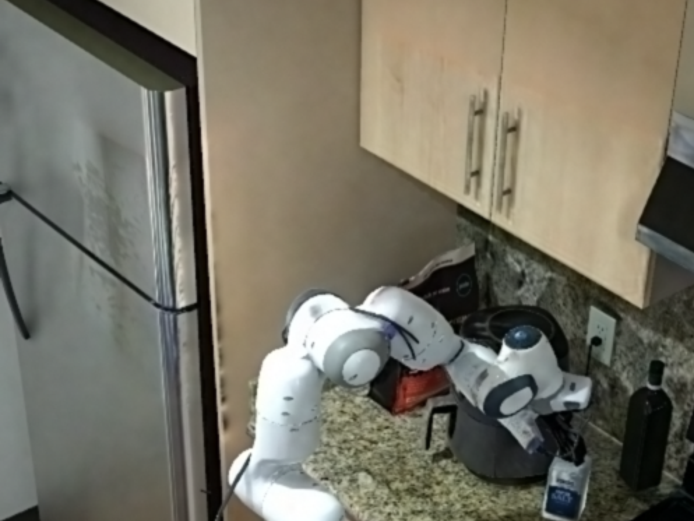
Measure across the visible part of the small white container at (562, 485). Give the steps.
True span ≈ 8.4 cm
Edges: (546, 484), (586, 491)
Apparent span = √((586 - 546)² + (491 - 484)²) = 41 px
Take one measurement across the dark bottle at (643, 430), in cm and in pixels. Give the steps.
True span ≈ 9.2 cm
Edges: (625, 428), (668, 435)
Apparent span = √((668 - 625)² + (435 - 428)²) = 44 px
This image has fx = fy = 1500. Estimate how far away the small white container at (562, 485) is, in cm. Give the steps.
Distance = focal length · true span / apparent span = 1500 · 8.4 / 41 = 307.3 cm
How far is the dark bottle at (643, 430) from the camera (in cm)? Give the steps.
Distance = focal length · true span / apparent span = 1500 · 9.2 / 44 = 313.6 cm
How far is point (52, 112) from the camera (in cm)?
311.8
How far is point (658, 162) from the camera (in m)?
2.570
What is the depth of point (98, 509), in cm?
371.3
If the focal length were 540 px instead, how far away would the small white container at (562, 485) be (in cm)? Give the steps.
Distance = focal length · true span / apparent span = 540 · 8.4 / 41 = 110.6 cm
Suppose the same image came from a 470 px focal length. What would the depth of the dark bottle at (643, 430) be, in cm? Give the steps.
Distance = focal length · true span / apparent span = 470 · 9.2 / 44 = 98.3 cm
